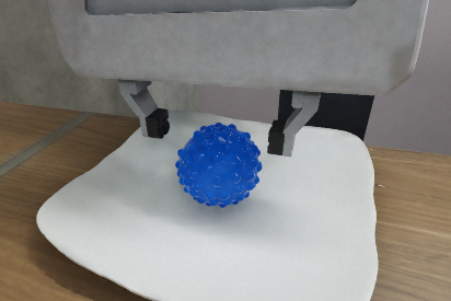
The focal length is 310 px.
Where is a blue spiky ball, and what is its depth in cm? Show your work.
Position in the image: (215, 171)
Edge pixels: (192, 196), (248, 133)
Apparent size = √((248 − 192)² + (196 − 133)²) = 84 px
Real size ≈ 5.9 cm
Distance = focal length × real size / apparent size = 310 × 5.9 / 84 = 21.8 cm
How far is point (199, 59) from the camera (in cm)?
17.2
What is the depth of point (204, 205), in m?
0.234
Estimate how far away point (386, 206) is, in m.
0.225
